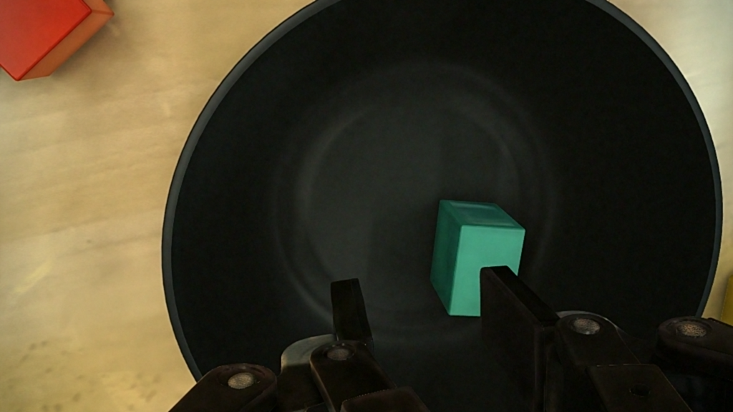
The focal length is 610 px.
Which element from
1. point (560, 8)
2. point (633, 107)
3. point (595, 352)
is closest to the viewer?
point (595, 352)

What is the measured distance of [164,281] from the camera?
6.79 inches

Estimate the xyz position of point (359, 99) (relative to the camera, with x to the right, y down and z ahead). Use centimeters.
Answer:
(-0.3, -4.0, 22.8)

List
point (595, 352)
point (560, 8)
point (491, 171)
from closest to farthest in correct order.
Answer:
point (595, 352)
point (560, 8)
point (491, 171)

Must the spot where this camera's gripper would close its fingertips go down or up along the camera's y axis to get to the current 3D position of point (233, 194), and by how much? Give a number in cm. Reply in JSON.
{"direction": "up", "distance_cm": 3.2}

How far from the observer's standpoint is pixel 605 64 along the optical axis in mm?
192

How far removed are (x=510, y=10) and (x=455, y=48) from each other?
0.036 m

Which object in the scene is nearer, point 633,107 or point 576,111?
point 633,107

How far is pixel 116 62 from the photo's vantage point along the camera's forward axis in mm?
216

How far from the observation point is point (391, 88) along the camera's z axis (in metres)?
0.229

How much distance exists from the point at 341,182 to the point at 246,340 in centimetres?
6.8

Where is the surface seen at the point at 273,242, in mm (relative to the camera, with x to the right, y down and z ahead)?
(-36, 14, 238)

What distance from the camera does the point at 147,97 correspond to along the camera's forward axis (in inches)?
8.68

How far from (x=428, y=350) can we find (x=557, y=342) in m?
0.142

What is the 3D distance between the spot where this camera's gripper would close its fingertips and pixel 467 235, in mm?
52

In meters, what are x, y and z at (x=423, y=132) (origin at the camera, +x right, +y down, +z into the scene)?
(0.022, -0.028, 0.232)

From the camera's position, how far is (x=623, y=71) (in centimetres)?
18.9

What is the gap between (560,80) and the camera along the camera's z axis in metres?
0.216

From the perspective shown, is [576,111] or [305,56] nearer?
[305,56]

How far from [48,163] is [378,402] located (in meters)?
0.182

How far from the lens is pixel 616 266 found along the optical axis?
228 millimetres

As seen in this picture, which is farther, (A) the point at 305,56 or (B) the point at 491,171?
(B) the point at 491,171

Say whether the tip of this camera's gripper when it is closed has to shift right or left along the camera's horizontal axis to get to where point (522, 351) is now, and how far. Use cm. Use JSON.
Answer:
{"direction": "right", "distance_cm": 2.1}

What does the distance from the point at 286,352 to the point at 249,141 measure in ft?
0.325

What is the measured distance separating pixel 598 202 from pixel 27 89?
0.212 meters

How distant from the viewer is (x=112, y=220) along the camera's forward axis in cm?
23.1

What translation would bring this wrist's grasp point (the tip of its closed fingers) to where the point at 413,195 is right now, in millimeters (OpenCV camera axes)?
(5, -32, 74)
